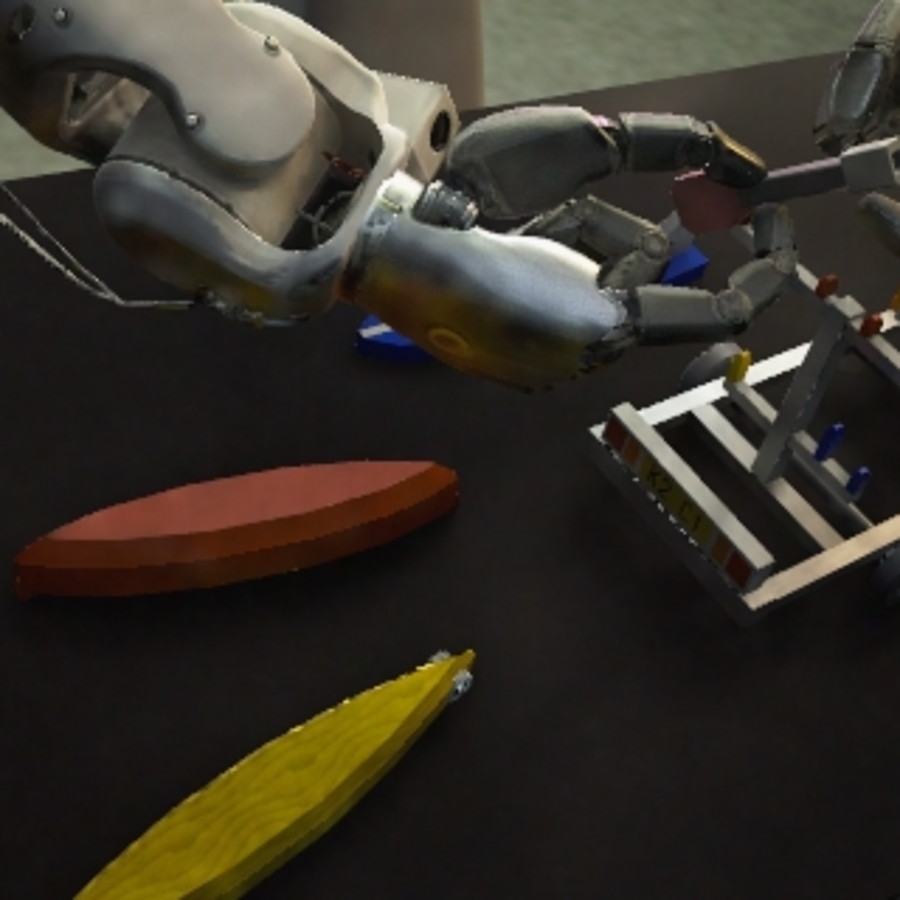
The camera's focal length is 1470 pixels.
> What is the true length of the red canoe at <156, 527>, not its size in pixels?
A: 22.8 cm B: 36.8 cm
A
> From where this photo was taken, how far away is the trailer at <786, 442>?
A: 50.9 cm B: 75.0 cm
B
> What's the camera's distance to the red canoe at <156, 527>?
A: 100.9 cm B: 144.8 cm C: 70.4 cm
C
